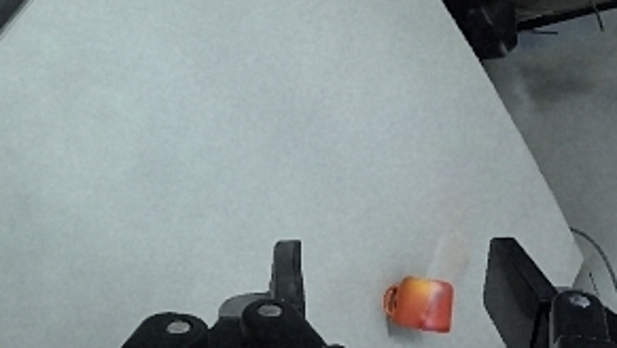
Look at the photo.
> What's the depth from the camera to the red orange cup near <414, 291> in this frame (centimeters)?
~55.1 centimeters.
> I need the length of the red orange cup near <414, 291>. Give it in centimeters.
~6.5 centimeters.
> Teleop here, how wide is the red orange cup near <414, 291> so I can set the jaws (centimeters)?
~4.6 centimeters.
